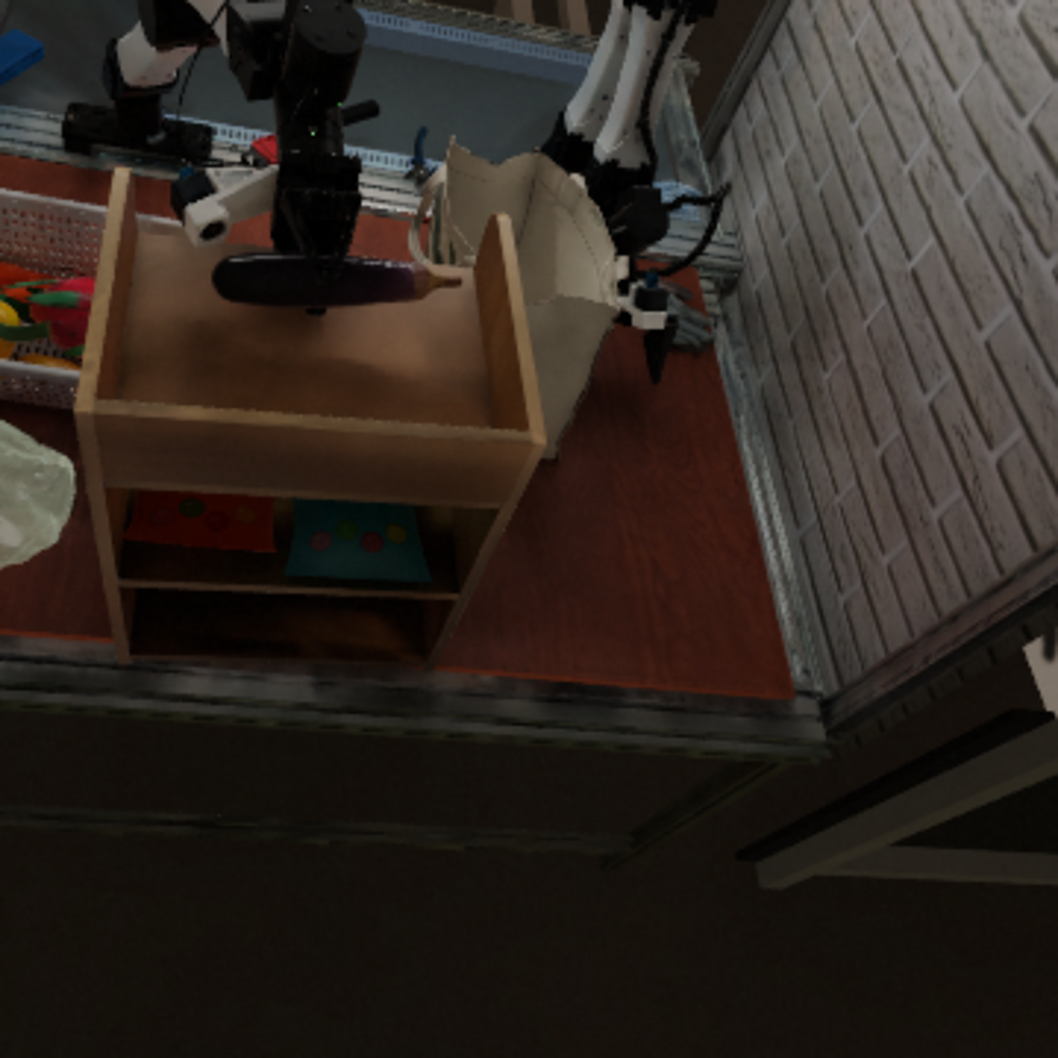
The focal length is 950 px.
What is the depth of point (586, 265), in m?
1.116
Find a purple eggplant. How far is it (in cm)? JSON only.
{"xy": [389, 280], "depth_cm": 76.2}
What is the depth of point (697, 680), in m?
1.076
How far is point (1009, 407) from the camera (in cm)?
91.8
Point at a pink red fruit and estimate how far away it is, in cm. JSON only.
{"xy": [54, 310], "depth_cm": 106.0}
